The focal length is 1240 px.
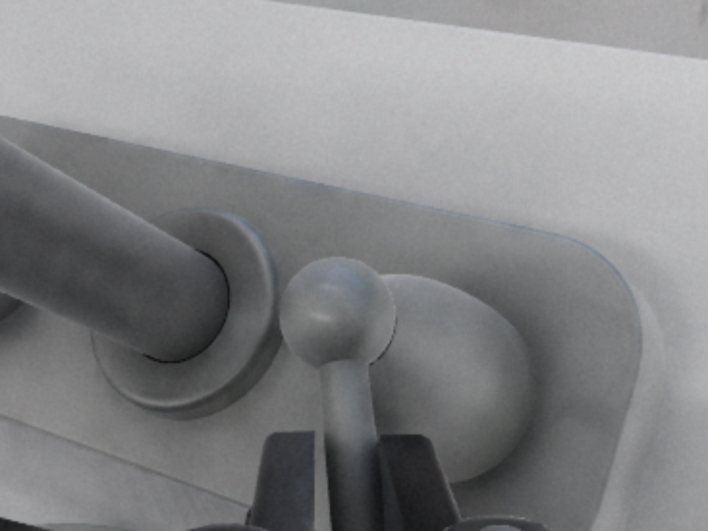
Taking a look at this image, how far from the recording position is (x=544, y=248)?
7.86 inches

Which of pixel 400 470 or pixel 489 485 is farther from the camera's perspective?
pixel 489 485

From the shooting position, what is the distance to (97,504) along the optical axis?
0.235 m

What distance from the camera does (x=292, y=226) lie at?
0.717 feet

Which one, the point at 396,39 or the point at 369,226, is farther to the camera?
the point at 396,39

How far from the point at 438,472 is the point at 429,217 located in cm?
7.6

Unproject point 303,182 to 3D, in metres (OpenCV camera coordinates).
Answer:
(-0.009, -0.015, 0.221)

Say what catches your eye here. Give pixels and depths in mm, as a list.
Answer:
- tap knob (469, 373): 173 mm
- grey tap spout (161, 300): 195 mm

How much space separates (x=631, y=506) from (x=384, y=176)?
7.5cm

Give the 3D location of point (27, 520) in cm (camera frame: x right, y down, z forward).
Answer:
(-6.3, 4.9, 24.0)

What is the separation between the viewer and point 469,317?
0.176 m

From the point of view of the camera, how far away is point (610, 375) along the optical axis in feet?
0.622

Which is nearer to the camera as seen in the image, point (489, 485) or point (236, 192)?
point (489, 485)

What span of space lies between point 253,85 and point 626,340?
9.8 cm

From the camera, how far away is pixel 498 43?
232mm

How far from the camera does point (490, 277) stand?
0.661 feet

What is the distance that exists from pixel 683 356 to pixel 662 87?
1.88 inches

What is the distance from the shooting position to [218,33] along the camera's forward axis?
10.15 inches
